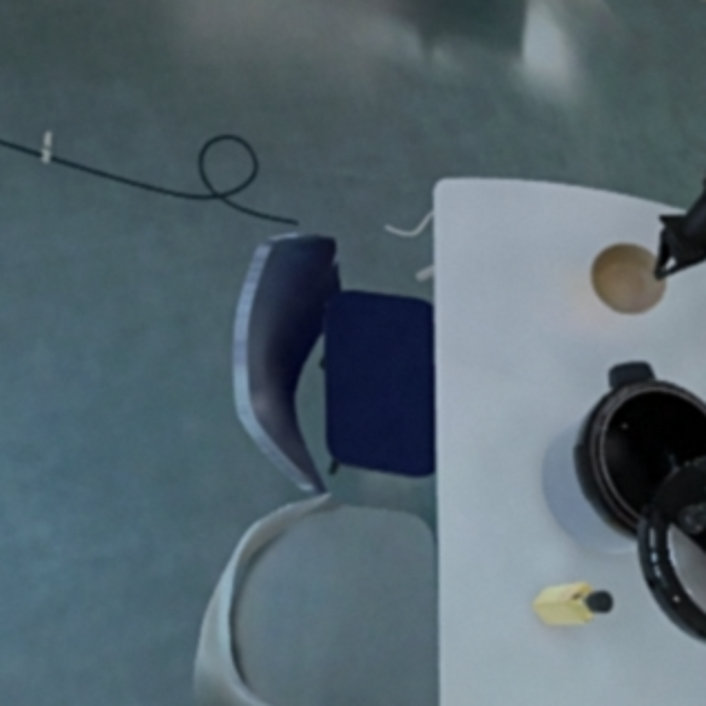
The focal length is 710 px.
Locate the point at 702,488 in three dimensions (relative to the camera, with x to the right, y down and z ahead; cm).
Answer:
(44.9, 17.4, 85.2)

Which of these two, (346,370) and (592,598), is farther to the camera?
(346,370)

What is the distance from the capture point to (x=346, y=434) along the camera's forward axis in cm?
146.6

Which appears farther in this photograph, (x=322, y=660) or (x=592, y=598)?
(x=322, y=660)

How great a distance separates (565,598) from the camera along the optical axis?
97.1cm

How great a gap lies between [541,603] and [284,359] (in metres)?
0.861

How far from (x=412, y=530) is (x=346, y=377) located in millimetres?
348

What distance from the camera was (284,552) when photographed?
1.368 m

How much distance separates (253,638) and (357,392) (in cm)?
51.8

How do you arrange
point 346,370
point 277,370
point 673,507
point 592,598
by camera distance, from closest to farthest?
point 673,507, point 592,598, point 346,370, point 277,370

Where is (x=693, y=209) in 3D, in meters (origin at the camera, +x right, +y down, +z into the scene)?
(0.470, -0.199, 0.934)

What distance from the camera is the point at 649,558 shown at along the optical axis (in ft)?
2.746

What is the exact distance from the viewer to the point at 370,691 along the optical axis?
1292mm

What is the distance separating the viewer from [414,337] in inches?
61.56

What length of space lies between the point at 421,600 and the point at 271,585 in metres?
0.291

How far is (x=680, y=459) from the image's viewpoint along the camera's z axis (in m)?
1.106

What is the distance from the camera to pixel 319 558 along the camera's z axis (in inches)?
53.95
